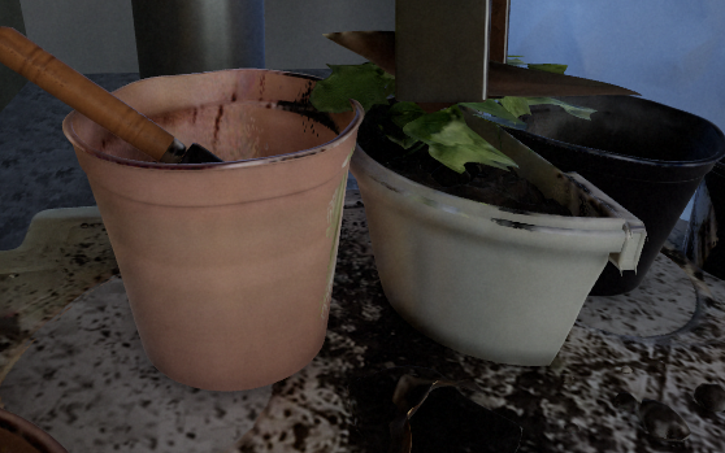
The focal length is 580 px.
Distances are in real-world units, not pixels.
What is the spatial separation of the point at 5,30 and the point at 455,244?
0.229 meters

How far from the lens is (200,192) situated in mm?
229

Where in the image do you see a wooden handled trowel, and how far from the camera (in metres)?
[131, 130], 0.270 metres

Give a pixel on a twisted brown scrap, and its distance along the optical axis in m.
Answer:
(400, 444), 0.263 m

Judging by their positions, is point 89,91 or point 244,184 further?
point 89,91

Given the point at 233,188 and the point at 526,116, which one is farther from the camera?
the point at 526,116

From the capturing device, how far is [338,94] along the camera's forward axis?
0.310 metres

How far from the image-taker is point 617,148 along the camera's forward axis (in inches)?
17.36

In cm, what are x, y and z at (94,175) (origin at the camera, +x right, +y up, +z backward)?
(-11.7, 2.3, -24.8)

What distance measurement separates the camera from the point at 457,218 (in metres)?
0.267

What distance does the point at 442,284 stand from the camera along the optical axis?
1.010ft

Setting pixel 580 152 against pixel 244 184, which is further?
pixel 580 152

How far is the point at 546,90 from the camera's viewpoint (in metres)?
0.189

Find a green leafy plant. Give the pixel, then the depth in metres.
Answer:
(398, 129), 0.292 metres

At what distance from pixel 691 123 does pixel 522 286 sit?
208mm

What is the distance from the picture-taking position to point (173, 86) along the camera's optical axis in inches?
13.40

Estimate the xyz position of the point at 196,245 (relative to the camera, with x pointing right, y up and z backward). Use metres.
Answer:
(-0.071, -0.008, -0.244)

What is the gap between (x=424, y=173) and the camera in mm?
326

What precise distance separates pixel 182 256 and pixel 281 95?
0.469 feet

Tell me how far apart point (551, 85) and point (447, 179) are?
15.2cm
